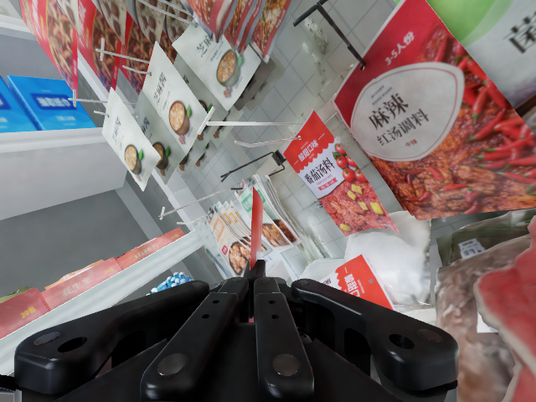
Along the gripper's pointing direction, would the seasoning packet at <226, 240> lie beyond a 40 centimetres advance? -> No
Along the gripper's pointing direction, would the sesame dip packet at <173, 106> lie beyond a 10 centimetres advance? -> Yes
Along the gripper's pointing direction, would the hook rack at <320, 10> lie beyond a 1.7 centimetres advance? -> Yes
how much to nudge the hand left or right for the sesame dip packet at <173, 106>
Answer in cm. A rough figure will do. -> About 18 centimetres left, I think.
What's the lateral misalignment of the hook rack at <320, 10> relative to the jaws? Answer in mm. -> Roughly 55 millimetres right.
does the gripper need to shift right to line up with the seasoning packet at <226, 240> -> No
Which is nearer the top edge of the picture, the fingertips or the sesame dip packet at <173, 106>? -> The sesame dip packet at <173, 106> is nearer the top of the picture than the fingertips.
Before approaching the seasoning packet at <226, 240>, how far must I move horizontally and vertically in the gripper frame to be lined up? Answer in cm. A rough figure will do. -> It's 8 centimetres left and 3 centimetres down in the gripper's frame.
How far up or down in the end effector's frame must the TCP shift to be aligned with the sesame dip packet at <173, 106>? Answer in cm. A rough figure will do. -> The up/down offset of the sesame dip packet at <173, 106> from the tool axis, in the gripper's own frame, is 24 centimetres up.
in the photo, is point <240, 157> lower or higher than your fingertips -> In the photo, point <240, 157> appears higher than the fingertips.
